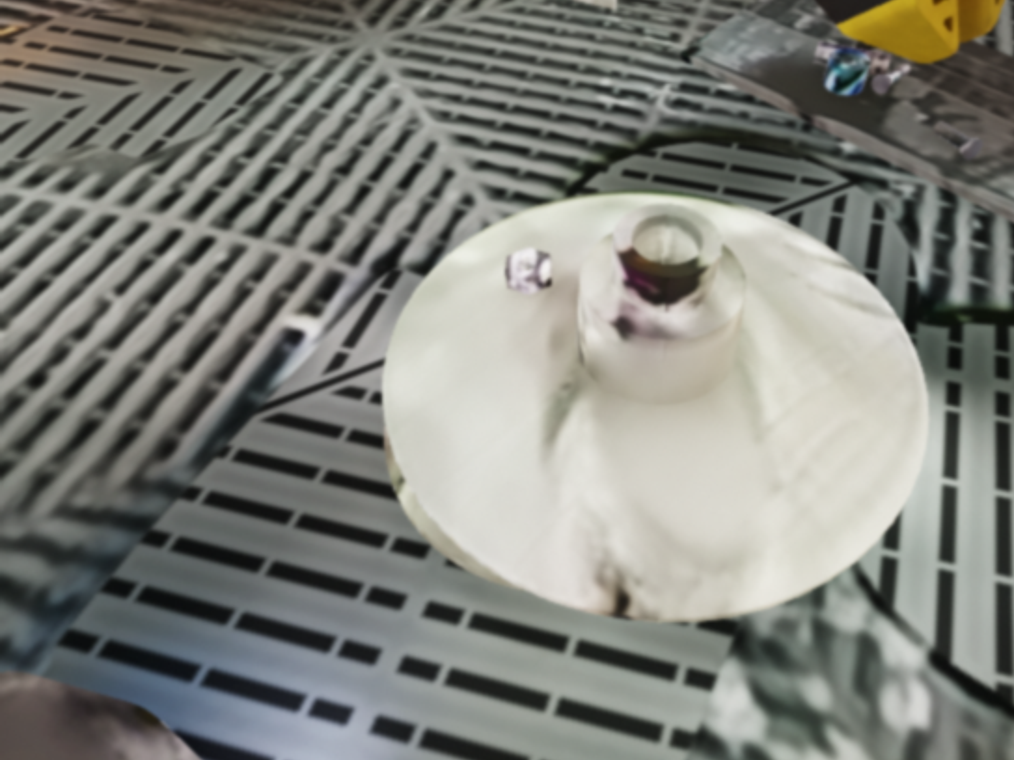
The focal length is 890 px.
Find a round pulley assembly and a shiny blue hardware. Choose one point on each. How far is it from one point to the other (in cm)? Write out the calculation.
Round pulley assembly: at (720, 470), depth ≈ 20.0 cm
Shiny blue hardware: at (852, 77), depth ≈ 38.6 cm
Difference across the image ≈ 16.3 cm
Depth difference = 38.6 - 20.0 = 18.6 cm
Total distance = √(difference across the image² + depth difference²) = √(16.3² + 18.6²) = 24.7 cm
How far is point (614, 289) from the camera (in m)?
0.20
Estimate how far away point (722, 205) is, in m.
0.27
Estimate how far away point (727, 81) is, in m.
0.41
